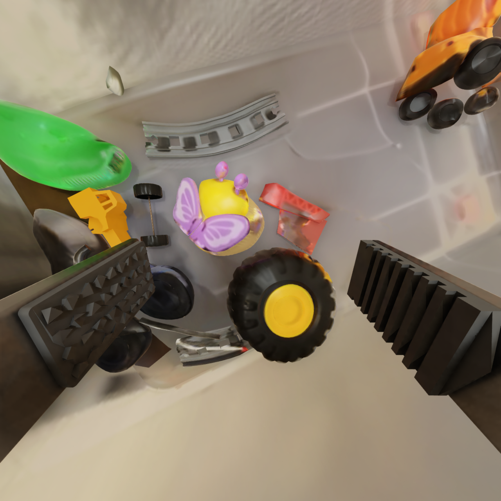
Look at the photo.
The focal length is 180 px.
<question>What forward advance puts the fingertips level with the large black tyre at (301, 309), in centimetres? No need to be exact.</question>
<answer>4</answer>
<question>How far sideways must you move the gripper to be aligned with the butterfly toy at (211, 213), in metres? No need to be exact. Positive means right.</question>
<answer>-0.03</answer>
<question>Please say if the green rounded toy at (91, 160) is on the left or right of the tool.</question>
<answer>left</answer>
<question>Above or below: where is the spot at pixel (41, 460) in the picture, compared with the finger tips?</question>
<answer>below</answer>
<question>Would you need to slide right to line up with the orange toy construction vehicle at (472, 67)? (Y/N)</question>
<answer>Y</answer>
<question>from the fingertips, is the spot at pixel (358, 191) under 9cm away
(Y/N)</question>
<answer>N</answer>
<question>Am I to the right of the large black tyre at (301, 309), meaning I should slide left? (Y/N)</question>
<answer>N</answer>
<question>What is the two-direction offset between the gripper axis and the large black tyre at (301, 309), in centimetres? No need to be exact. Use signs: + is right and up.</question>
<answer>[4, -6]</answer>
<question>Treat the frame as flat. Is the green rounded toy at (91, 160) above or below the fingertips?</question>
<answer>above</answer>
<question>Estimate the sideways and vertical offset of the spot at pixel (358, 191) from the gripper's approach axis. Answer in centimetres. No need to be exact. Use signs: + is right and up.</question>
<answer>[10, 2]</answer>
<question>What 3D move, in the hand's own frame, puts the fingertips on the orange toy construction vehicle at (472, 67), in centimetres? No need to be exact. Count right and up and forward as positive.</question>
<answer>[15, 10, 10]</answer>
